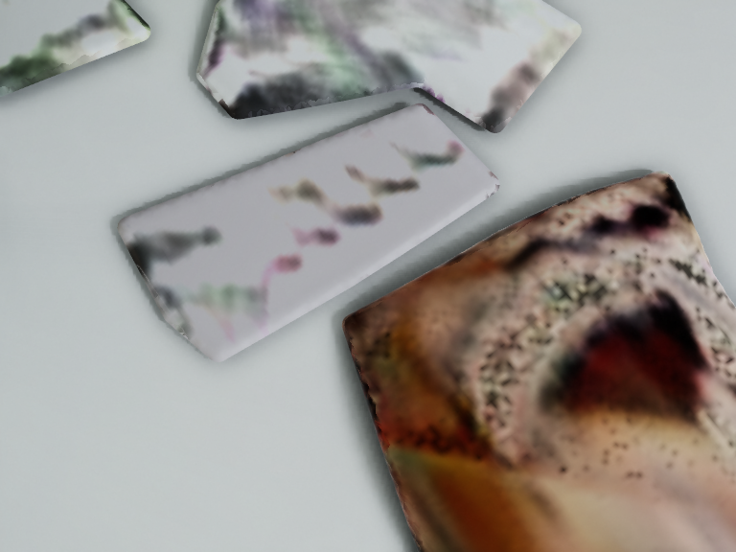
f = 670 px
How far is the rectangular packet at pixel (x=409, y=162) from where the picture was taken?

about 25.9 cm

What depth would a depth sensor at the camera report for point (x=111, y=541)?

about 23.6 cm

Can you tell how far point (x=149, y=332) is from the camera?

about 24.9 cm

